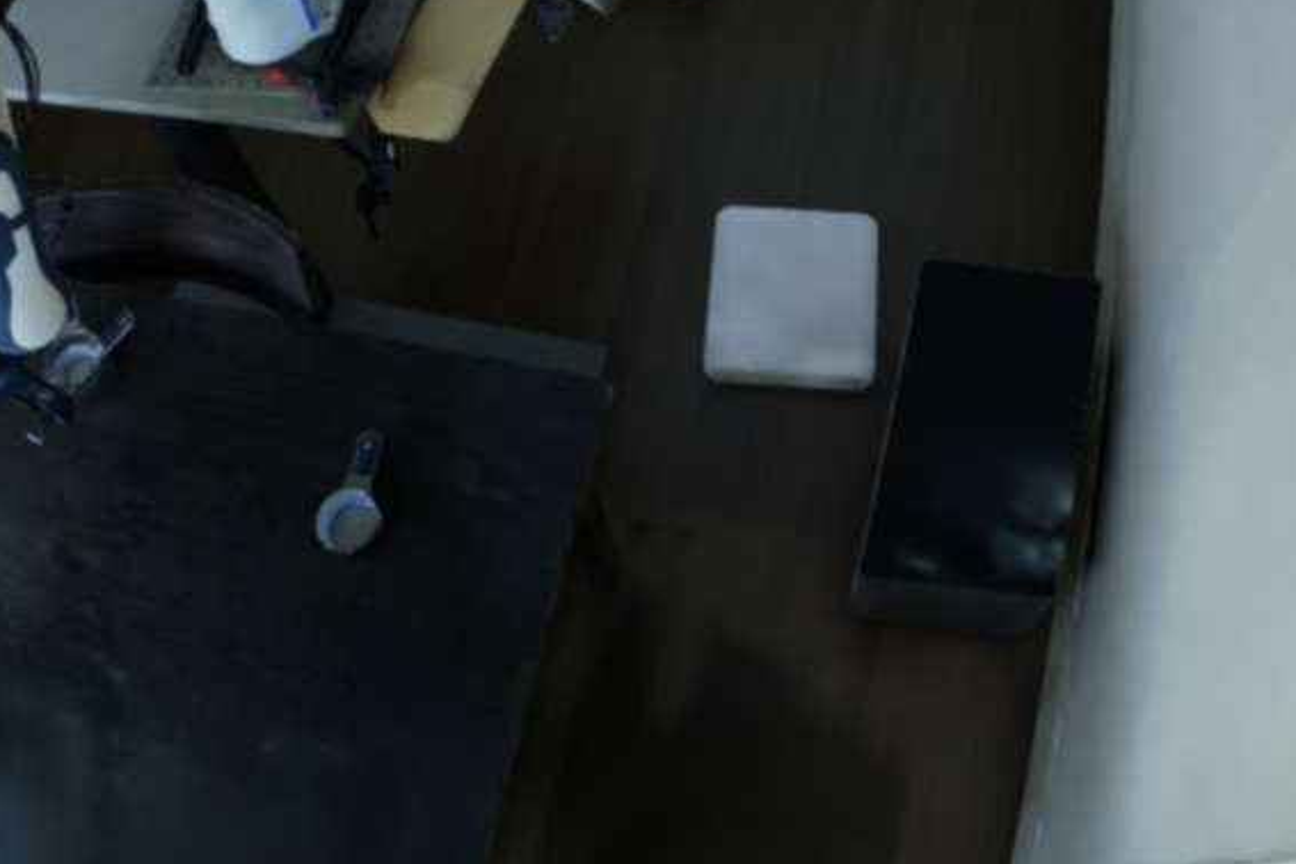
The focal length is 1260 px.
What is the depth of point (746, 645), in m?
2.074
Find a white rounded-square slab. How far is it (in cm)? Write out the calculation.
Pixel: (764, 330)
Edges: (709, 292), (875, 303)
Apparent size = √((875 - 709)² + (303 - 292)²) = 166 px
Real size ≈ 29.7 cm
Distance from the camera = focal length × real size / apparent size = 1260 × 29.7 / 166 = 225.4 cm
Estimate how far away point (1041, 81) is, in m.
2.425
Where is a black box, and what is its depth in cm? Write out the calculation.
Pixel: (981, 412)
Edges: (948, 628), (1008, 267)
Apparent size = √((1008 - 948)² + (628 - 267)²) = 366 px
Real size ≈ 58.4 cm
Distance from the camera = focal length × real size / apparent size = 1260 × 58.4 / 366 = 201.0 cm
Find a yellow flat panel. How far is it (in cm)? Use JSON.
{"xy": [460, 24], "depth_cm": 149.2}
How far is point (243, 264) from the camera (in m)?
1.505
